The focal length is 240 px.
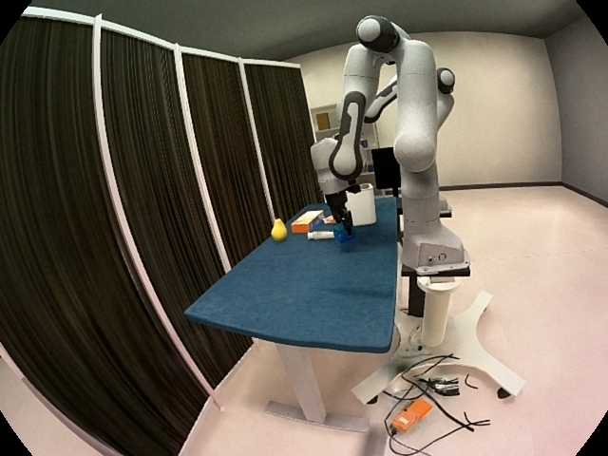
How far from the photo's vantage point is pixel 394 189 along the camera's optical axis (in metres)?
2.438

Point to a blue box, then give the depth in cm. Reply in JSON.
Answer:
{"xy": [337, 230], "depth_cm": 85.3}

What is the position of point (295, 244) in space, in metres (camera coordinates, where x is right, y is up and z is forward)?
(-0.034, -0.071, 1.037)

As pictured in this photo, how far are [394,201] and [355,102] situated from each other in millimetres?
882

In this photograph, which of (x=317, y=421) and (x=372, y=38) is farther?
(x=317, y=421)

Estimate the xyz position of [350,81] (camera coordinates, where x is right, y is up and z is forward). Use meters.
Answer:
(0.132, 0.420, 0.603)

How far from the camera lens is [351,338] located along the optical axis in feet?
1.546

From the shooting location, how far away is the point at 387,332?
46.2 cm

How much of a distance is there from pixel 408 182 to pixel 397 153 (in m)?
0.139

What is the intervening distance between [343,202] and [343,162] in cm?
19.2

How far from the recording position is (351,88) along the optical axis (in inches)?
23.67

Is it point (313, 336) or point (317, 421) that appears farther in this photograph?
point (317, 421)

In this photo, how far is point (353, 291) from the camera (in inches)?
25.03

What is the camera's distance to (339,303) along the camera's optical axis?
598mm

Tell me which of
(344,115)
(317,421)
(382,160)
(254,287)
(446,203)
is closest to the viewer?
(344,115)

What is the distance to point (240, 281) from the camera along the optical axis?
80.8 centimetres

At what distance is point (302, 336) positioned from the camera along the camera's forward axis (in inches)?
19.95

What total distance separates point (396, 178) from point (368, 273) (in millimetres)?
1913
